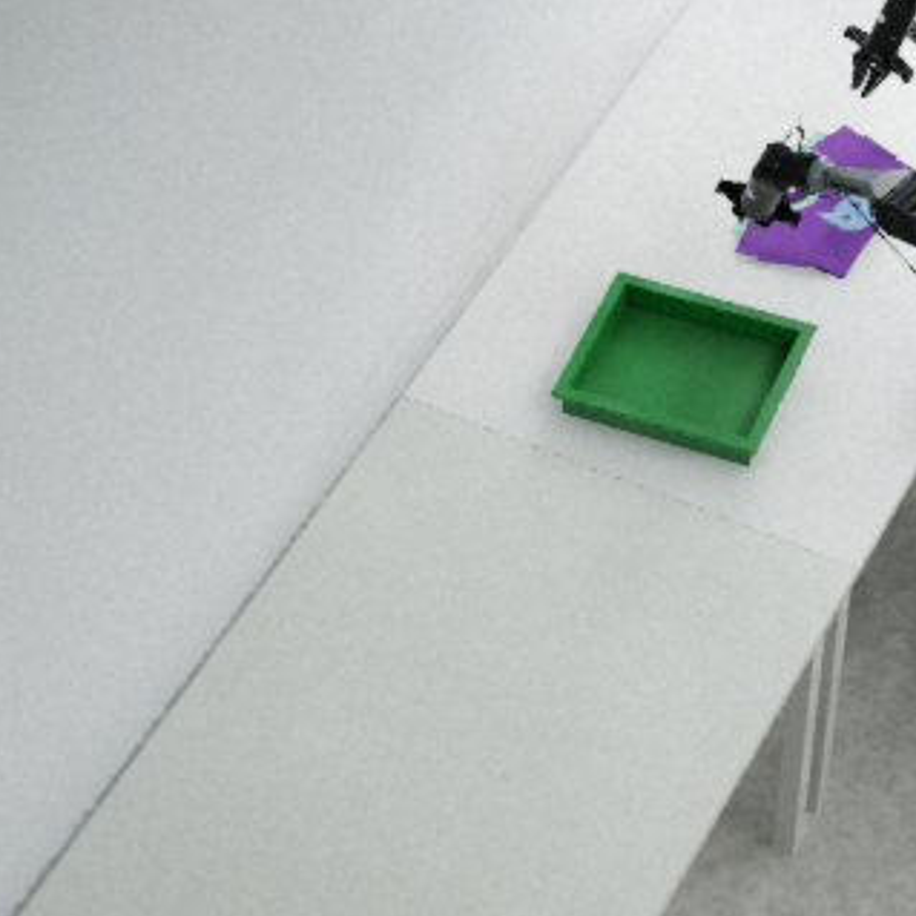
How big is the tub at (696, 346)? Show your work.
Real span ≈ 34.4 cm
Edges: (580, 337), (783, 396)
Span in pixels = √((783 − 580)² + (396 − 337)²) = 211 px
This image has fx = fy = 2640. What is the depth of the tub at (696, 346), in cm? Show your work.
Distance from the camera = focal length × real span ÷ span in pixels = 2640 × 34.4 ÷ 211 = 430.4 cm
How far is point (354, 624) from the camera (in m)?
4.020
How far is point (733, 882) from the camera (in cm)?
458.5
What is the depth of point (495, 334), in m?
4.360
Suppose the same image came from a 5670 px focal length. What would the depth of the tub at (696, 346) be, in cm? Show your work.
Distance from the camera = focal length × real span ÷ span in pixels = 5670 × 34.4 ÷ 211 = 924.4 cm
